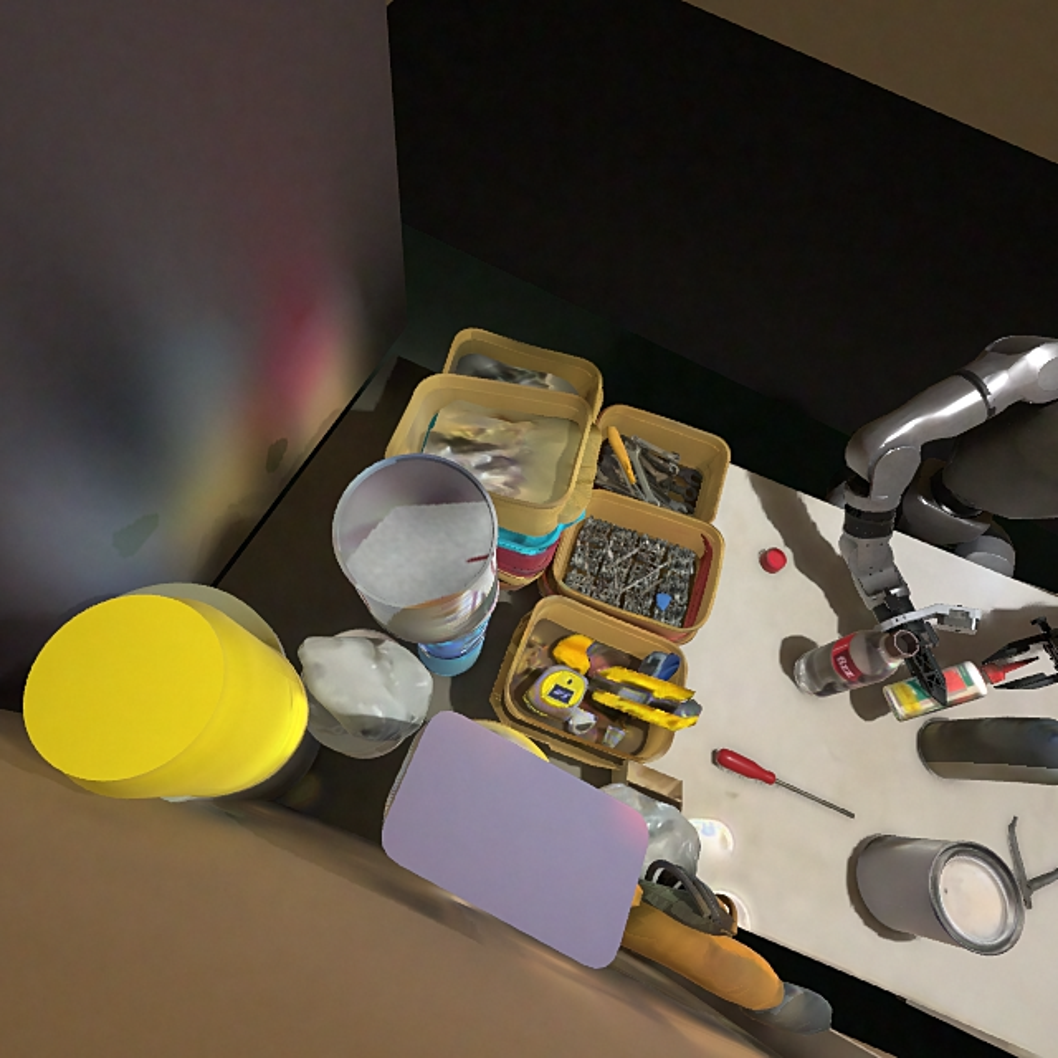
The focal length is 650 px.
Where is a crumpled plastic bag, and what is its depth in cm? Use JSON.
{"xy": [354, 698], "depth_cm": 53.7}
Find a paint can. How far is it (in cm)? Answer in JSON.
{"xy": [908, 868], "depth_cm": 73.4}
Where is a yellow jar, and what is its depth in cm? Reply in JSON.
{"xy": [151, 683], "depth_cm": 36.4}
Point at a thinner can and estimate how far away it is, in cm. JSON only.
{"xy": [528, 858], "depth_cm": 39.2}
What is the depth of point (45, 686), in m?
0.36
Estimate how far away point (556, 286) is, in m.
2.09
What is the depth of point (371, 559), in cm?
52.6
